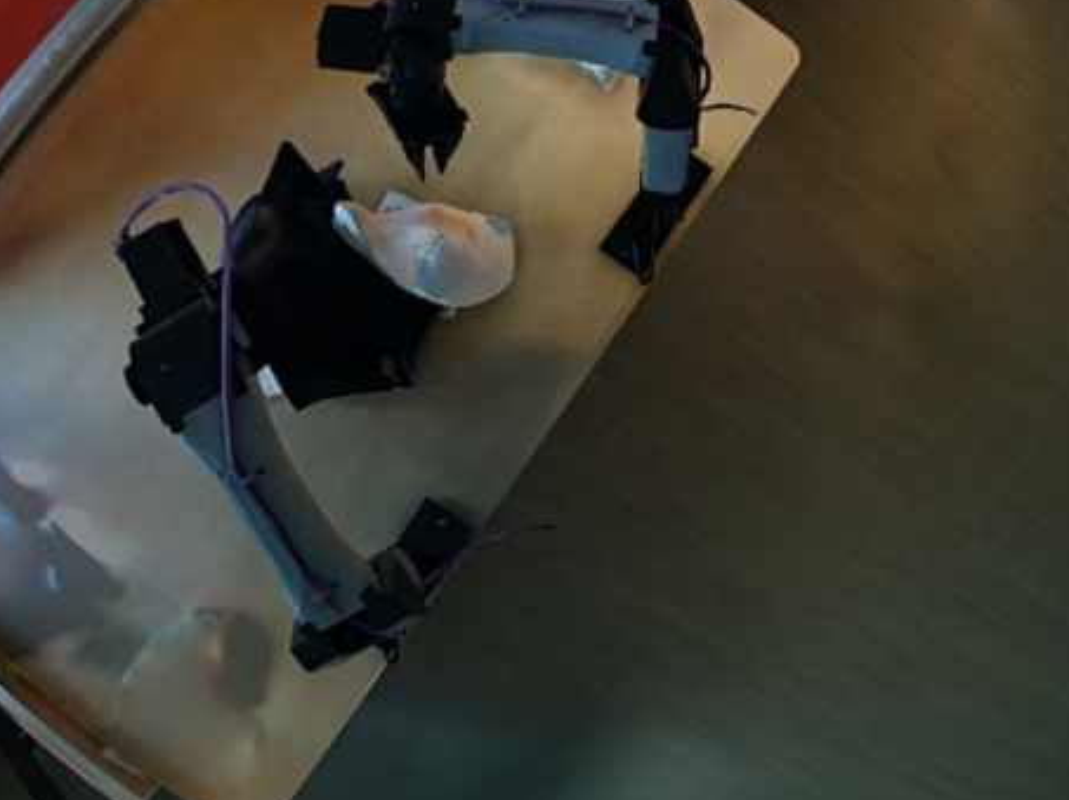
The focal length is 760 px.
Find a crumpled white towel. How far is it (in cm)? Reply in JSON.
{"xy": [449, 237], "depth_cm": 93.5}
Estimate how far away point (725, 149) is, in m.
1.15
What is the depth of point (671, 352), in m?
1.85
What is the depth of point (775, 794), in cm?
168.9
